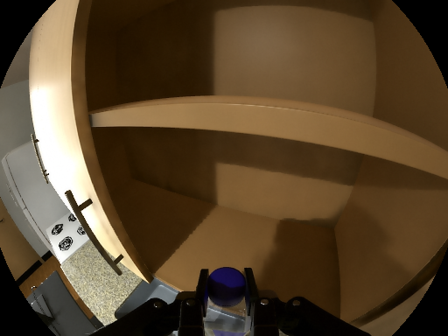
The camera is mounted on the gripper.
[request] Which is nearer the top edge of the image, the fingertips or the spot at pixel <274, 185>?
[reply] the spot at pixel <274, 185>
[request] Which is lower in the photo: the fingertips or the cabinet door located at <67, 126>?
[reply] the fingertips
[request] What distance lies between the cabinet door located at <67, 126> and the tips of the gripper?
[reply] 25.1 cm
